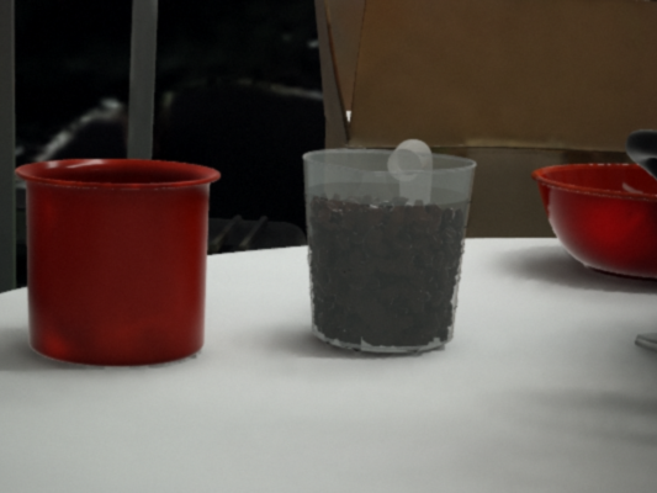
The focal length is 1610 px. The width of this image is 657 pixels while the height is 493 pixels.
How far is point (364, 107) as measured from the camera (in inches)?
49.23

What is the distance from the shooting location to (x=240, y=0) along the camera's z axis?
6.855 ft

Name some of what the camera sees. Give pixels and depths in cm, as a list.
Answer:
- red cup (85, 290): 68.3 cm

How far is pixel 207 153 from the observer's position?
212.9 cm

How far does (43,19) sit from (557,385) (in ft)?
5.072

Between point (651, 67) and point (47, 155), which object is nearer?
point (651, 67)

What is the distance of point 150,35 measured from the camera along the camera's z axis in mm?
1474

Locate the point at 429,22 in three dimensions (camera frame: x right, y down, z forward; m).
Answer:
(0.080, -0.177, 1.272)

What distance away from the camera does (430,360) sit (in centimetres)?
72.5

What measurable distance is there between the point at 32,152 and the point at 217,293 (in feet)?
4.390

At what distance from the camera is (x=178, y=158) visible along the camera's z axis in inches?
83.94

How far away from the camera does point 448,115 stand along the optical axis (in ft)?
4.110

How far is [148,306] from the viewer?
688 millimetres

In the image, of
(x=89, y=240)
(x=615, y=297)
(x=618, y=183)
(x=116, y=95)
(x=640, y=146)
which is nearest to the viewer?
(x=640, y=146)

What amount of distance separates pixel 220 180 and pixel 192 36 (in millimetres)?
193

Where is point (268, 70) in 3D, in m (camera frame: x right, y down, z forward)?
(-0.079, -0.230, 2.106)

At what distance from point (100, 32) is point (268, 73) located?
0.746ft

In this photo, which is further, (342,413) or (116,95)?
(116,95)
